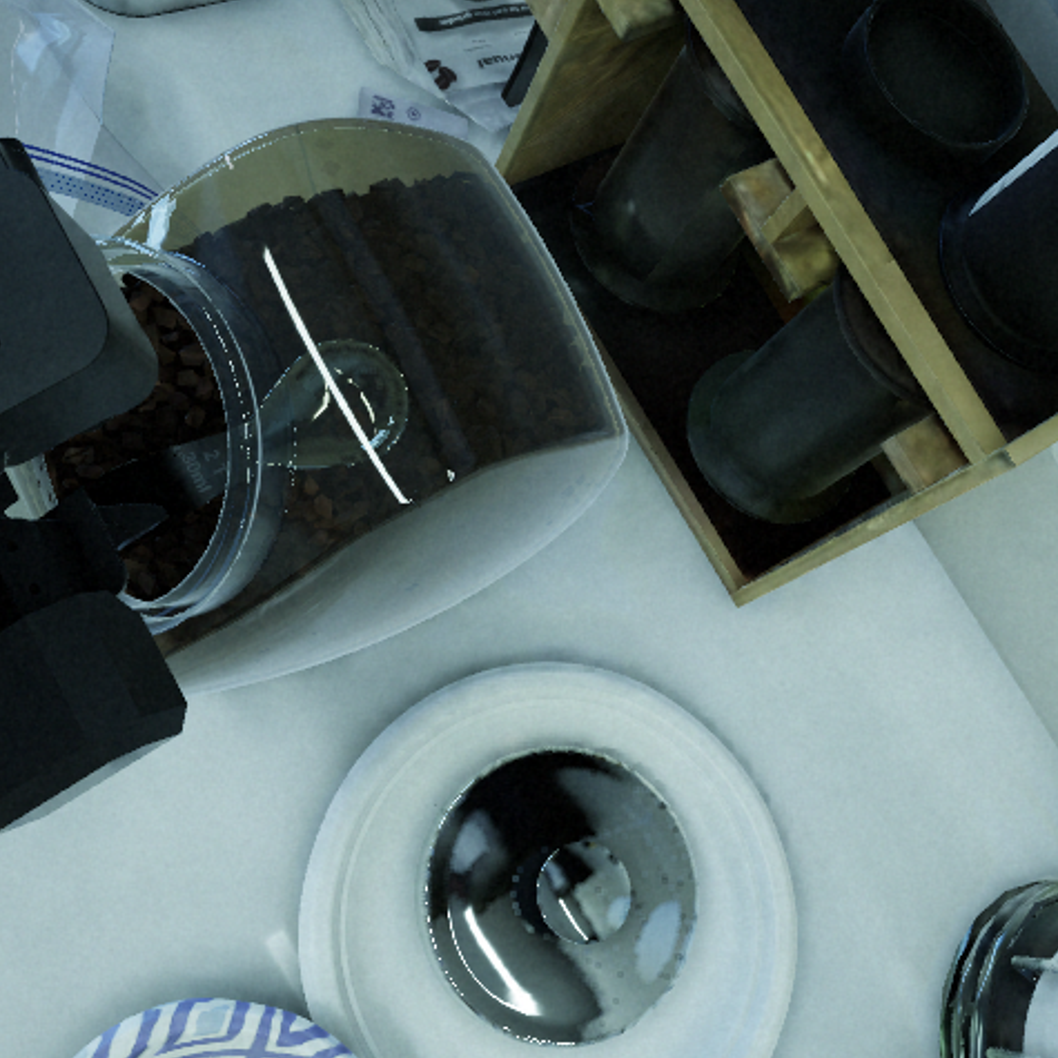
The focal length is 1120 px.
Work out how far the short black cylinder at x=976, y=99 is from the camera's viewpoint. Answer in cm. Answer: 42.7cm
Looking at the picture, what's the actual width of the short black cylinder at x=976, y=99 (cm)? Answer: 6.9cm
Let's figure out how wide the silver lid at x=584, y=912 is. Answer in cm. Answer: 13.0cm
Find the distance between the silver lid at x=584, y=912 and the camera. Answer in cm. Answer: 46.2cm
